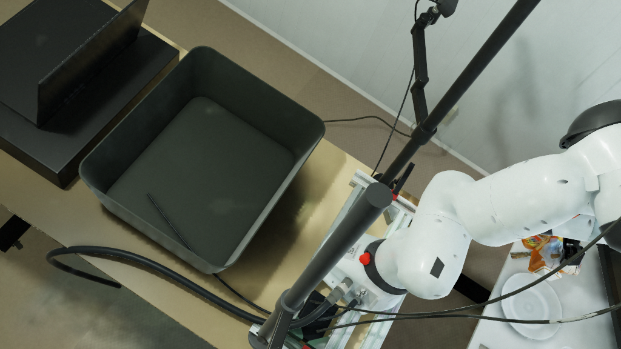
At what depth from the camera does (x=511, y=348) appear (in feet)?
4.408

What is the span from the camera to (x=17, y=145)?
3.869 ft

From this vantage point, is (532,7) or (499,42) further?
(499,42)

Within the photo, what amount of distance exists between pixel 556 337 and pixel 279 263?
73.6 cm

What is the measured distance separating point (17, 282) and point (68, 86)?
0.985m

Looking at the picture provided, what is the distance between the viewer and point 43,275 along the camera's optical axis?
1.868 m

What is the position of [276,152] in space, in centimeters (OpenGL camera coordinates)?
(-9.0, 5.7, -142.8)

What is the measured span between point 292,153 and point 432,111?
1.382ft

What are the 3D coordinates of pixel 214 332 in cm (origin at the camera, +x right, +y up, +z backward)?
(-21.1, -34.8, -119.8)

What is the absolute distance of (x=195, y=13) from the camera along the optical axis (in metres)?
2.554

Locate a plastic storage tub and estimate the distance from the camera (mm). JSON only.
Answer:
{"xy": [250, 136], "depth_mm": 1430}

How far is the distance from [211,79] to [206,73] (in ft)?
0.073

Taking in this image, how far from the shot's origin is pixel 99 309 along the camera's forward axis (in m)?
1.859

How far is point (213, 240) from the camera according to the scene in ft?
4.207

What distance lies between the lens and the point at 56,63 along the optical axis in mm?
1266

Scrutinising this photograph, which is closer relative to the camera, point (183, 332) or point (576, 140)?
point (576, 140)

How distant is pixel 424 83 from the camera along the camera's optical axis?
1.248 m

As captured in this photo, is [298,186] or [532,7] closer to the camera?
[532,7]
